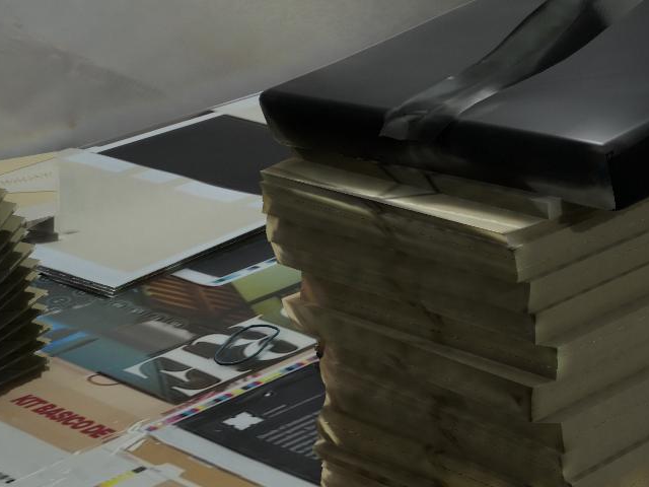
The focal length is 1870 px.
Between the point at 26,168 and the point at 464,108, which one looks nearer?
the point at 464,108

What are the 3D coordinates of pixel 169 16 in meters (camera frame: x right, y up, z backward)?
(-0.165, 0.242, -1.993)

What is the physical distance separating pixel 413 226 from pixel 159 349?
56.3cm

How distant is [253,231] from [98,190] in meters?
0.22

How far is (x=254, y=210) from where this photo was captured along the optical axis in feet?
5.45

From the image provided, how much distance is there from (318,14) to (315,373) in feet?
2.89

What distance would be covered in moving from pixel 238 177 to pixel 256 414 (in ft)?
1.80

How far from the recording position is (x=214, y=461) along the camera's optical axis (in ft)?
3.99

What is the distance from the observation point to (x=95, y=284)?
60.22 inches

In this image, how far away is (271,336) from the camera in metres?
1.41

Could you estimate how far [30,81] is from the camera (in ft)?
6.18

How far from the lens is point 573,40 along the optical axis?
0.91m

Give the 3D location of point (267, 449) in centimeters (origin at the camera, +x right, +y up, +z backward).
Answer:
(-3.8, -13.6, -122.8)

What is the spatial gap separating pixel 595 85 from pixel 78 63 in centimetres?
108.8

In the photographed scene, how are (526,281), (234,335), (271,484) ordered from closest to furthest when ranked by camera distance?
(526,281)
(271,484)
(234,335)

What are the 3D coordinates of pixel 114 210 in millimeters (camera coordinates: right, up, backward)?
(-192, 30, -1702)

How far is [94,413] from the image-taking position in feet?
4.27

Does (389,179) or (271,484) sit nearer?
(389,179)

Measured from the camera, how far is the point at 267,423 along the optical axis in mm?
1266

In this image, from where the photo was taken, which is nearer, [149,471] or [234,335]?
[149,471]

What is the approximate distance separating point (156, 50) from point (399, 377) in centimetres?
111.9

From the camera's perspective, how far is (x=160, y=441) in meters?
1.25

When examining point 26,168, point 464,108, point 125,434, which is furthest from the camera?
point 26,168
